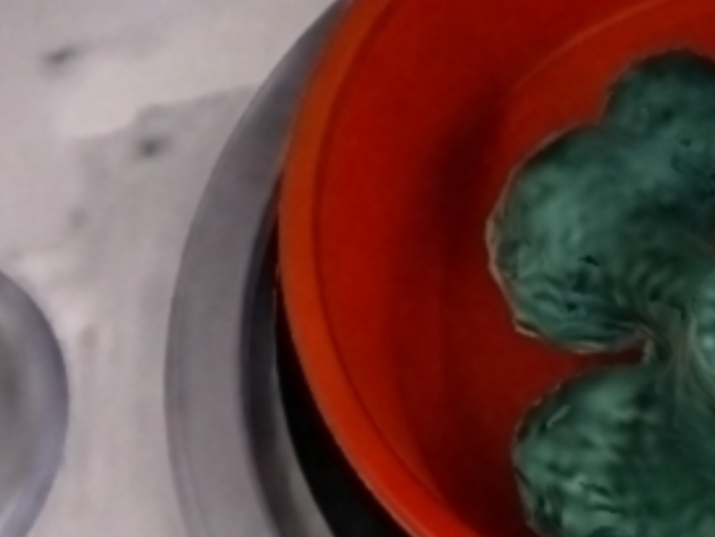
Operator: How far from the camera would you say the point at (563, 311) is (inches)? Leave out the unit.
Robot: 6.0
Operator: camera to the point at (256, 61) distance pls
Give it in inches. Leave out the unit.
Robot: 8.9
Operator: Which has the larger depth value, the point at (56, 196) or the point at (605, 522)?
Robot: point at (56, 196)
